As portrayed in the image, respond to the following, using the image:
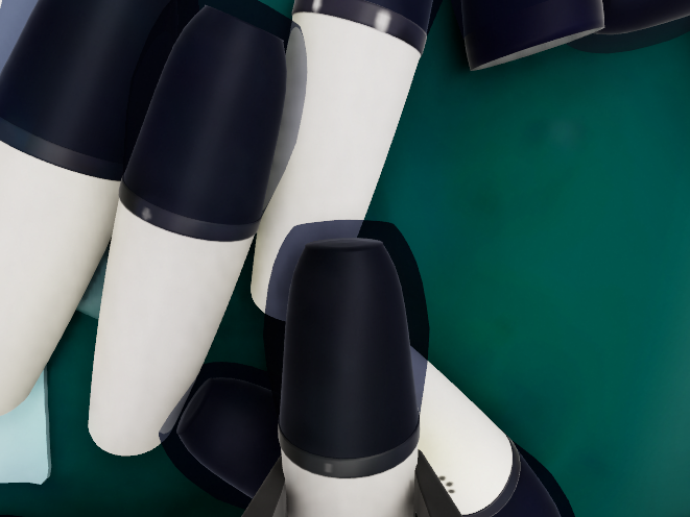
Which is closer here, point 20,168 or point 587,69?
point 20,168

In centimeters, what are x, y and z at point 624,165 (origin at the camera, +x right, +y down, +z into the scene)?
(10.5, -3.5, 15.4)

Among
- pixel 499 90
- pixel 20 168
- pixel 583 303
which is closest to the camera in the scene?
pixel 20 168

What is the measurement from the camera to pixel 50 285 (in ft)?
0.369

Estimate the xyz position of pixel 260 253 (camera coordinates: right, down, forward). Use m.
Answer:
(-0.025, -0.002, 0.125)

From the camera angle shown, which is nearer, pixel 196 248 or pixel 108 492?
pixel 196 248

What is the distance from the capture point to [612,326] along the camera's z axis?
174mm

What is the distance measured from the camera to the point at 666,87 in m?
0.147

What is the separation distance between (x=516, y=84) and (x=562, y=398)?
13.3 cm

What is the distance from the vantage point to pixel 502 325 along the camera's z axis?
0.168m

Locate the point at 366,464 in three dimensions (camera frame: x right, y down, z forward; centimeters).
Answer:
(0.5, 4.6, 9.4)

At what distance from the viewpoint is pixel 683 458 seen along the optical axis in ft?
0.661

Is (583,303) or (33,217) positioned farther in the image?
(583,303)

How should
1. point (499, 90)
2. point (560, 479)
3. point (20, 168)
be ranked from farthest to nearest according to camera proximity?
point (560, 479) → point (499, 90) → point (20, 168)

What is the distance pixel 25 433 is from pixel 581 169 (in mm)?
226

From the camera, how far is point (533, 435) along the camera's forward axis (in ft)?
0.611

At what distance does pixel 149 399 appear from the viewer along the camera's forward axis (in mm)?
125

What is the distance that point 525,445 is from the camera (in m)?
0.188

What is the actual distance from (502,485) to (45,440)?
166 millimetres

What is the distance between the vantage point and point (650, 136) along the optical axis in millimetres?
151

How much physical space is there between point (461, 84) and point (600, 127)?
5.6 centimetres

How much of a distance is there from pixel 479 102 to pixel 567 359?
114 millimetres

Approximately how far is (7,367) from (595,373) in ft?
0.699
